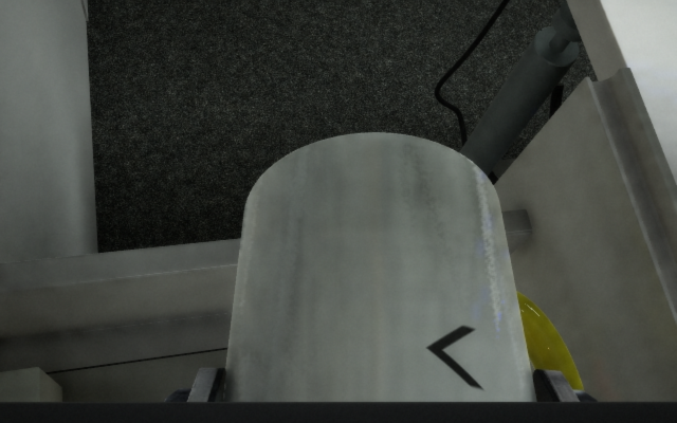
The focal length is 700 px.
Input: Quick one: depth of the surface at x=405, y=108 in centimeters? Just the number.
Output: 127.6
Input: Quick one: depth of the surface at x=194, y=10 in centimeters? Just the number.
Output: 128.6
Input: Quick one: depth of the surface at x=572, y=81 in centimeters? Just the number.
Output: 136.7
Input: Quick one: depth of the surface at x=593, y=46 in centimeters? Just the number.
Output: 42.9
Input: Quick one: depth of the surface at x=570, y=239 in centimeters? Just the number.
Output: 30.0
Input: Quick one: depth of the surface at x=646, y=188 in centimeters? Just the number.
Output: 26.5
